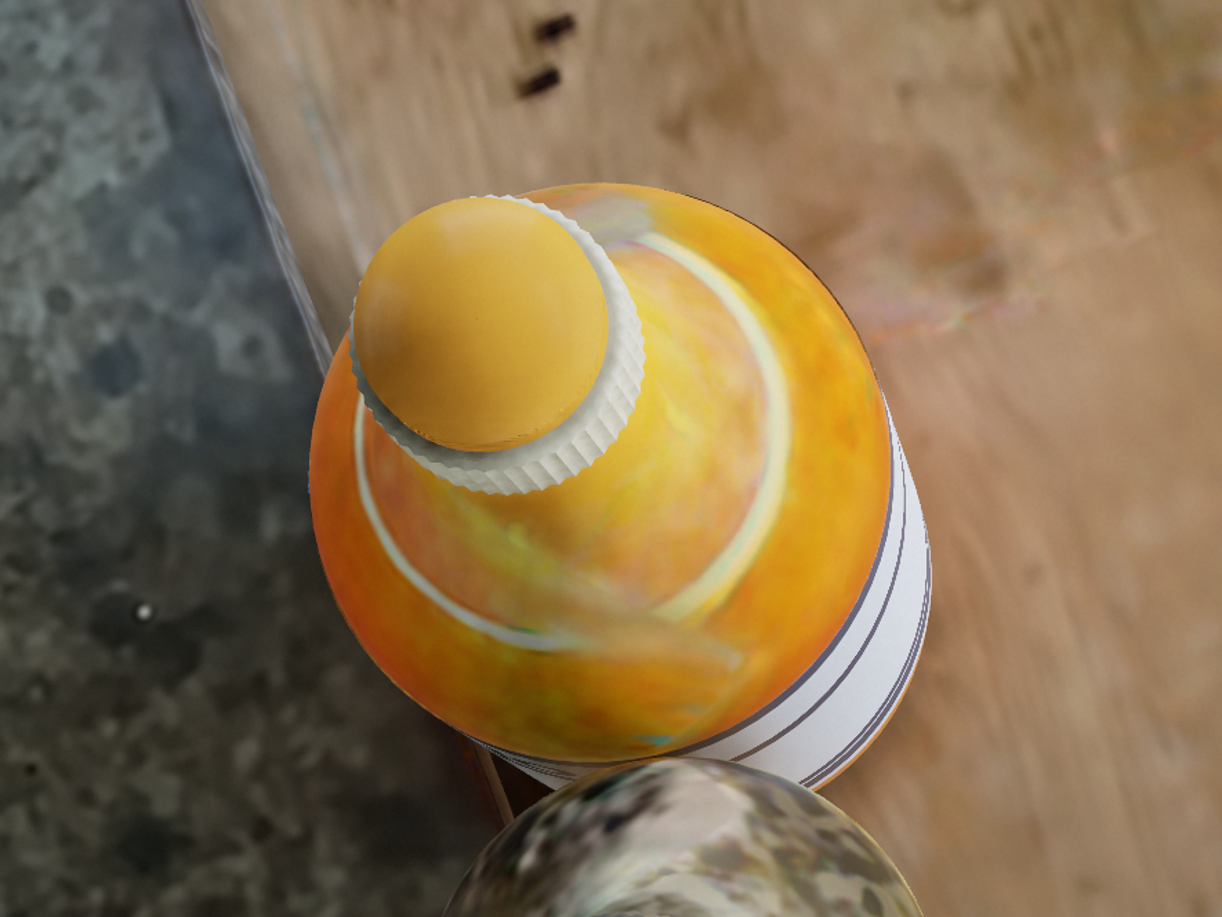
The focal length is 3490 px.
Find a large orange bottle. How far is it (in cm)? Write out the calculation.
Position in the image: (731, 544)
Endpoints: (309, 483), (915, 489)
Apparent size = √((915 − 309)² + (489 − 483)²) = 606 px
Real size ≈ 7.6 cm
Depth = focal length × real size / apparent size = 3490 × 7.6 / 606 = 43.8 cm
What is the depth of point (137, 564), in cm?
53.0
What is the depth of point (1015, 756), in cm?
52.4
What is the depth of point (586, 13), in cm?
55.1
